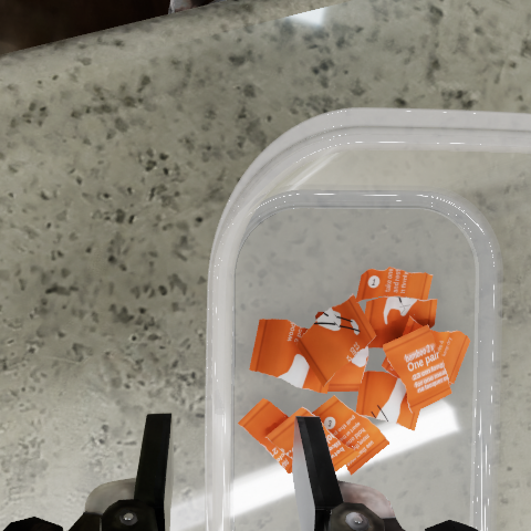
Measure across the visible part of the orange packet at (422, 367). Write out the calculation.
Real size ~ 1.6 cm
Edges: (400, 377), (442, 359)
Size in pixels = sqrt((442 - 400)**2 + (377 - 359)**2) = 46 px
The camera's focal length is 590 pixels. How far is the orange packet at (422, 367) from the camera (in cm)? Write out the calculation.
Distance from the camera = focal length * real size / size in pixels = 590 * 1.6 / 46 = 20.5 cm
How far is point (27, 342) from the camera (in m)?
0.199
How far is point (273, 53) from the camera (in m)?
0.207
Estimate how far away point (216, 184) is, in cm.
20.6
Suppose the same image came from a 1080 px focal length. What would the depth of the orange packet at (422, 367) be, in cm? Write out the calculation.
Distance from the camera = focal length * real size / size in pixels = 1080 * 1.6 / 46 = 37.6 cm
